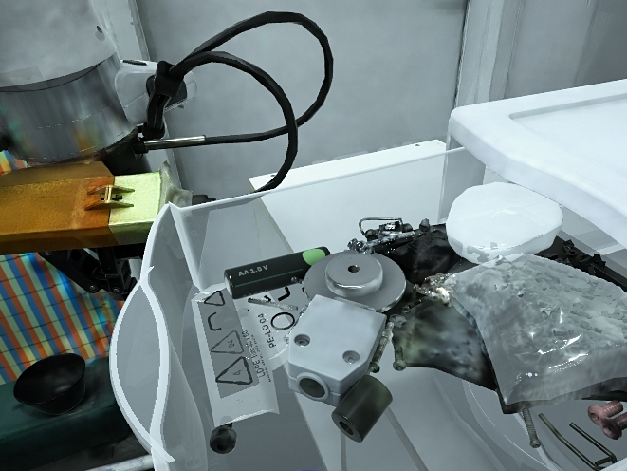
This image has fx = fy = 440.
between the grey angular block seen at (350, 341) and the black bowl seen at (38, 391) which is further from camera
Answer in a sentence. The black bowl is more distant.
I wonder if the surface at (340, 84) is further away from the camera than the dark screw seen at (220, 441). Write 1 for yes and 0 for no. 1
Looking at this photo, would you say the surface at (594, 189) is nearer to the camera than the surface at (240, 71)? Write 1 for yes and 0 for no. 1
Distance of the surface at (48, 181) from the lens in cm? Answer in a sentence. It's 25.6 cm away.
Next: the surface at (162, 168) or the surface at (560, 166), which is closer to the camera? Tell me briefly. Looks like the surface at (560, 166).
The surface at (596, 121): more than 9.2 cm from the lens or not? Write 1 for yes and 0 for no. 1
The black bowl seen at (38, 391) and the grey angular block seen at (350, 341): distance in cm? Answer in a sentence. They're about 115.7 cm apart.
